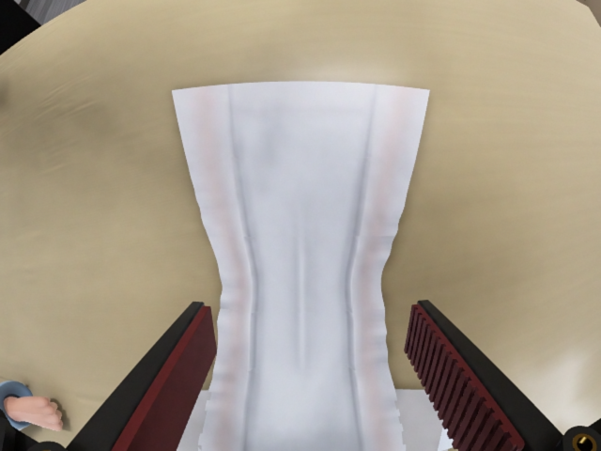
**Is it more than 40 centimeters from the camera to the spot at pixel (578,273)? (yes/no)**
no

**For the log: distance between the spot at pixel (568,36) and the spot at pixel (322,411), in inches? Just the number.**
19.1

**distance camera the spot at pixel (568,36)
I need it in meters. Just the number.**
0.200

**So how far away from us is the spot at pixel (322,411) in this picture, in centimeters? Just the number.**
16.7

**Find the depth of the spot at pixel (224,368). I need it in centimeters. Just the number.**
17.0

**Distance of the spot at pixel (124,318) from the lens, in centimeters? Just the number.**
17.7

